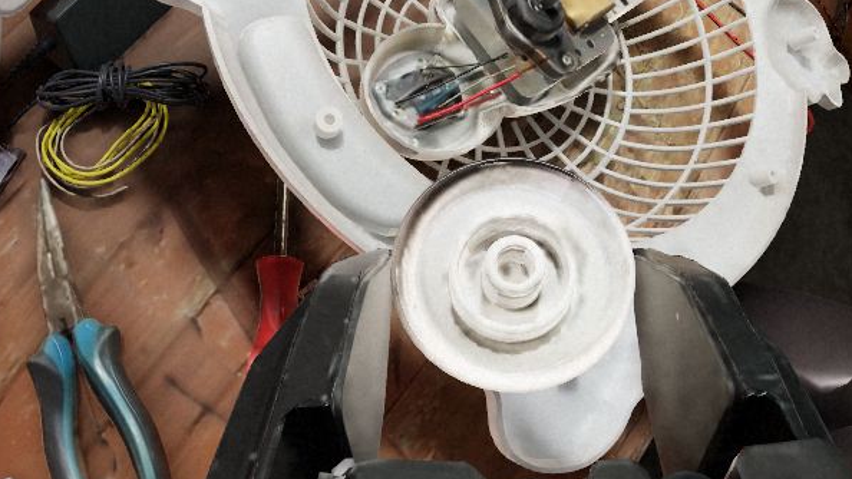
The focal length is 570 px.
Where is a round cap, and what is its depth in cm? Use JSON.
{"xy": [476, 290], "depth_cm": 11.2}
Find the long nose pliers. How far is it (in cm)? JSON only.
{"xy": [60, 396], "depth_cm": 18.5}
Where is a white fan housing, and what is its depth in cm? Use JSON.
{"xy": [475, 53], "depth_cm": 26.0}
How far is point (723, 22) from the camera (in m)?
0.361
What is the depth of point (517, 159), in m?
0.112
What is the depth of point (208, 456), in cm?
20.7
